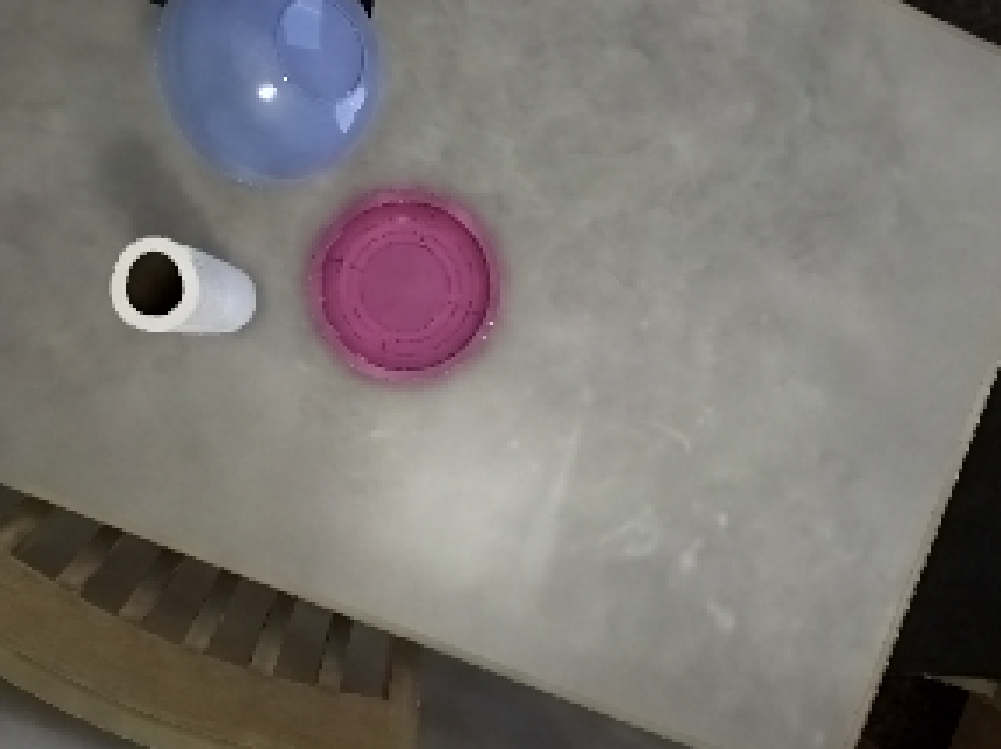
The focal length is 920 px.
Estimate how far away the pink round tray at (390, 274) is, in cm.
85.3
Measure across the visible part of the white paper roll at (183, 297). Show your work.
Physical span ≈ 5.5 cm
Edges: (183, 245), (183, 332)
Apparent span = 332 − 245 = 87 px
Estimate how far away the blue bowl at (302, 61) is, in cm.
58.1
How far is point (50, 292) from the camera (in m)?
0.843
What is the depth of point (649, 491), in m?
0.892
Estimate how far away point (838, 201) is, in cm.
91.0
